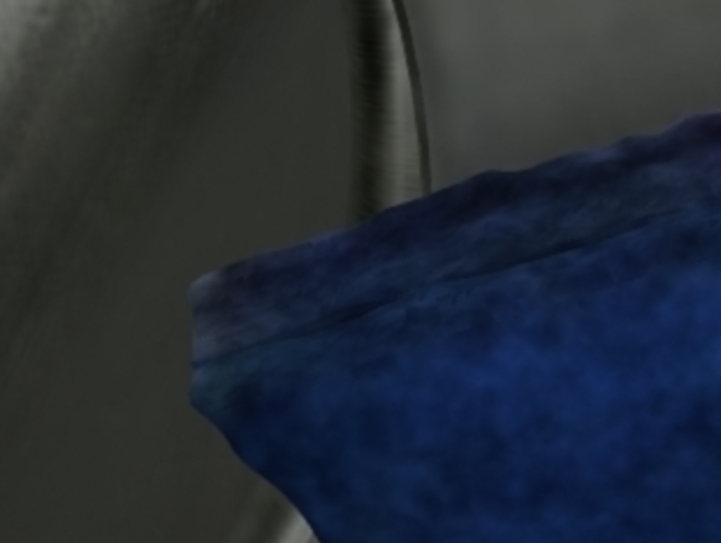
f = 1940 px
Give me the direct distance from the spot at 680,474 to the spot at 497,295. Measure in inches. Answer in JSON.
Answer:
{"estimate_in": 0.7}
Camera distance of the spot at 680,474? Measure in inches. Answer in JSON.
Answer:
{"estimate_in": 5.3}
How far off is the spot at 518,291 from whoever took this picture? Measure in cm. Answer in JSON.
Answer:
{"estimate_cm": 13.0}
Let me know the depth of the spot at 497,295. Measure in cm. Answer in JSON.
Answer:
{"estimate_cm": 13.0}
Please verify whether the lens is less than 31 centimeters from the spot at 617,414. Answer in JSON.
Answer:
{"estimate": true}
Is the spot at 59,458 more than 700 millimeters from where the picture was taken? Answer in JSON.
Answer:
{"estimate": false}
